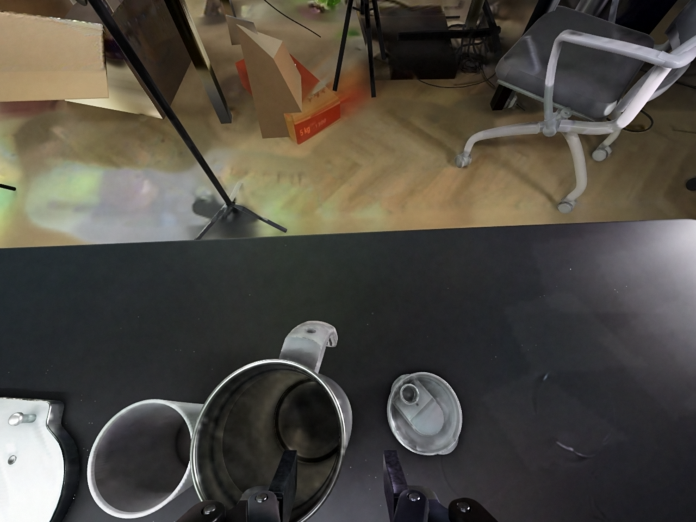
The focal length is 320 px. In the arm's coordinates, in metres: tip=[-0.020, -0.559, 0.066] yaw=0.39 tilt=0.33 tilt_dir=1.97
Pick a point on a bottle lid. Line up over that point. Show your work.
Bottle lid: pixel (421, 411)
Spot straight below the gripper: (342, 453)
Gap right in the image ≈ 0.091 m
Gap up in the image ≈ 0.022 m
Image right, in the arm's axes = (cos(yaw), sin(yaw)) = (cos(0.39), sin(0.39)) = (0.925, 0.380)
Image up, in the arm's axes = (-sin(yaw), cos(yaw)) = (-0.380, 0.925)
Move = gap right × image right + gap up × image up = 0.091 × (0.925, 0.380) + 0.022 × (-0.380, 0.925) = (0.076, 0.055) m
New position = tip + move = (-0.020, -0.559) + (0.076, 0.055) = (0.056, -0.504) m
Distance to move = √(0.076² + 0.055²) = 0.094 m
Already lined up (within 0.02 m)? 0.094 ≥ 0.02, so no
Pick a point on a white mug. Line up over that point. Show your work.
White mug: pixel (121, 463)
Spot straight below the gripper: (342, 453)
Gap right in the image ≈ -0.200 m
Gap up in the image ≈ -0.019 m
Image right, in the arm's axes = (cos(yaw), sin(yaw)) = (cos(0.39), sin(0.39)) = (0.925, 0.380)
Image up, in the arm's axes = (-sin(yaw), cos(yaw)) = (-0.380, 0.925)
Move = gap right × image right + gap up × image up = -0.200 × (0.925, 0.380) + (-0.019) × (-0.380, 0.925) = (-0.178, -0.094) m
New position = tip + move = (-0.020, -0.559) + (-0.178, -0.094) = (-0.198, -0.653) m
Distance to move = √((-0.178)² + (-0.094)²) = 0.201 m
Already lined up (within 0.02 m)? 0.201 ≥ 0.02, so no
